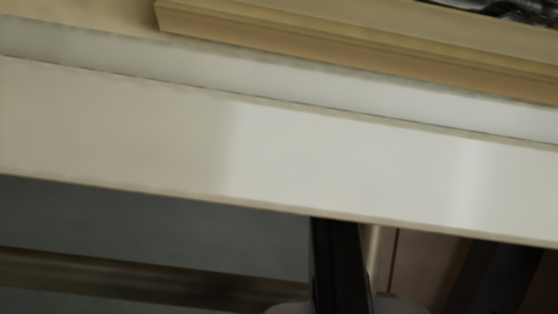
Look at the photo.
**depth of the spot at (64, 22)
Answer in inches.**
9.6

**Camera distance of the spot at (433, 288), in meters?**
1.012

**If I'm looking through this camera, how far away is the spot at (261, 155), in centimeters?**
9.8

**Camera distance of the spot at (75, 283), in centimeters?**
16.6

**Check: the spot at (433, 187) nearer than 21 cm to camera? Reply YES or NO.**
YES

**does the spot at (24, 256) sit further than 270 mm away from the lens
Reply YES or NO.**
NO

